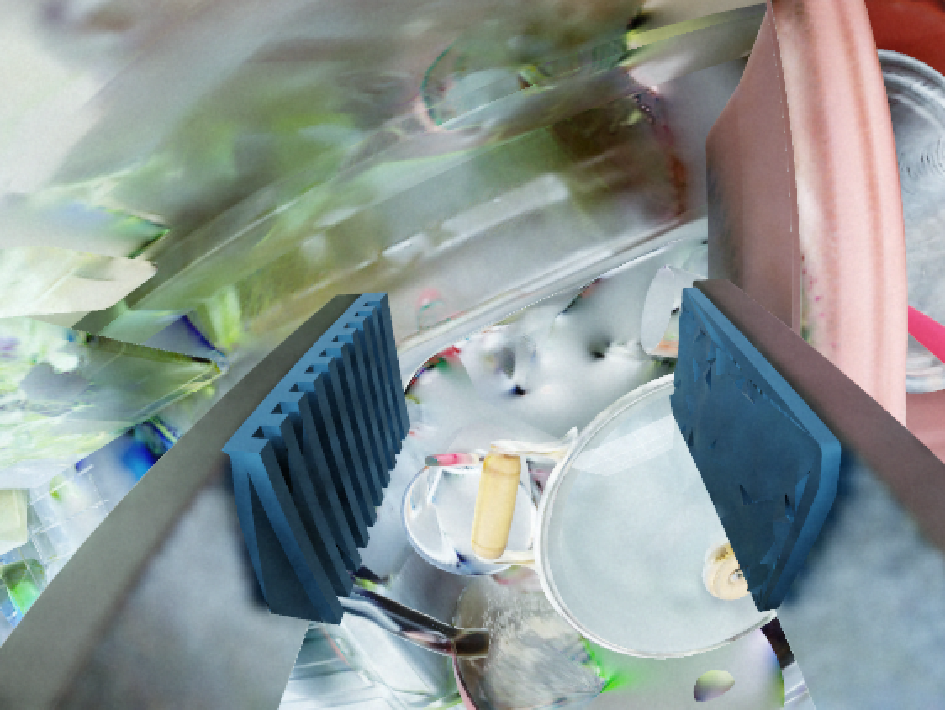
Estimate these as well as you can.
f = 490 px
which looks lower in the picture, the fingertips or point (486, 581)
Point (486, 581).

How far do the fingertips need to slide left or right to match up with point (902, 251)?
Right by 0.074 m.

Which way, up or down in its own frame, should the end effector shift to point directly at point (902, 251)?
Up.

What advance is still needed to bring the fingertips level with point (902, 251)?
0.010 m.

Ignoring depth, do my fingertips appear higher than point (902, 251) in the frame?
No.

